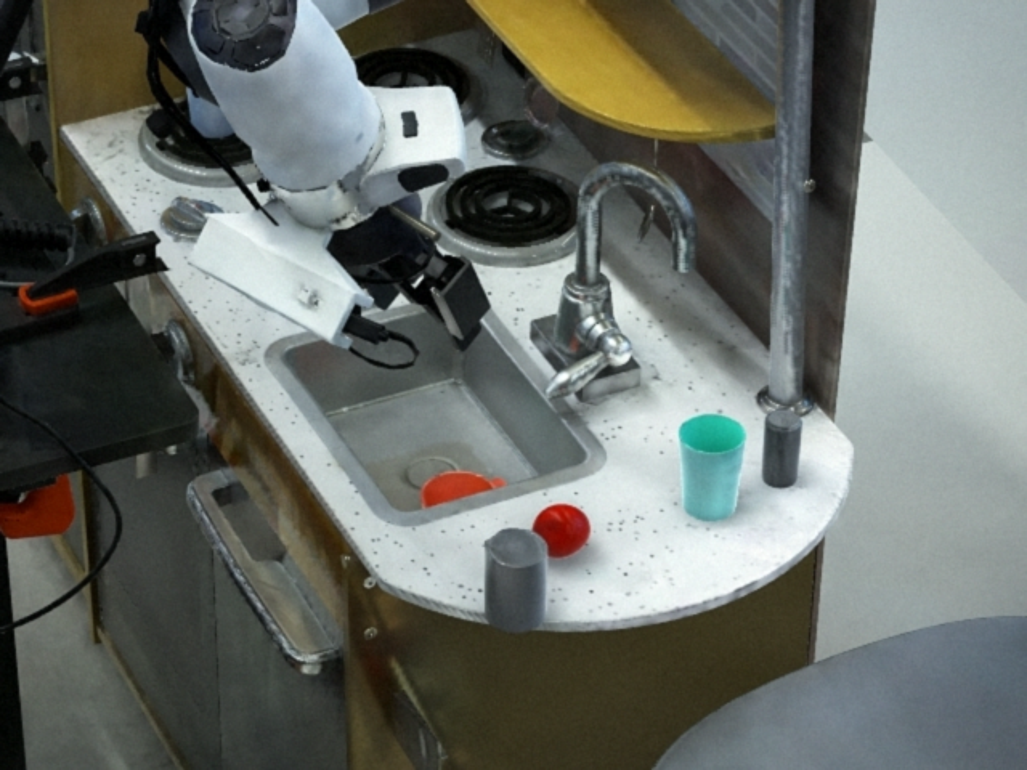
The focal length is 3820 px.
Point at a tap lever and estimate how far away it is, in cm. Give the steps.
Pixel: (564, 385)
Endpoints: (550, 379), (625, 335)
Size in the image = √((625 - 550)² + (379 - 335)²) = 87 px
Real size ≈ 6.5 cm
Distance from the camera = focal length · real size / size in the image = 3820 · 6.5 / 87 = 285.4 cm
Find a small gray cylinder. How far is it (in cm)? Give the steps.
Pixel: (782, 475)
Endpoints: (779, 487), (784, 409)
Size in the image = √((784 - 779)² + (487 - 409)²) = 78 px
Real size ≈ 5.9 cm
Distance from the camera = focal length · real size / size in the image = 3820 · 5.9 / 78 = 288.9 cm
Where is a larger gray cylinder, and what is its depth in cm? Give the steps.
Pixel: (522, 603)
Endpoints: (515, 528), (515, 633)
Size in the image = 633 - 528 = 105 px
Real size ≈ 7.4 cm
Distance from the camera = focal length · real size / size in the image = 3820 · 7.4 / 105 = 269.2 cm
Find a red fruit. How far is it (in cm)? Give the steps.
Pixel: (570, 531)
Endpoints: (549, 506), (575, 551)
Size in the image = √((575 - 549)² + (551 - 506)²) = 52 px
Real size ≈ 3.7 cm
Distance from the camera = focal length · real size / size in the image = 3820 · 3.7 / 52 = 271.8 cm
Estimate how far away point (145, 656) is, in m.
3.367
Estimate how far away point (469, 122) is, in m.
3.179
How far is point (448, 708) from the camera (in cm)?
285.3
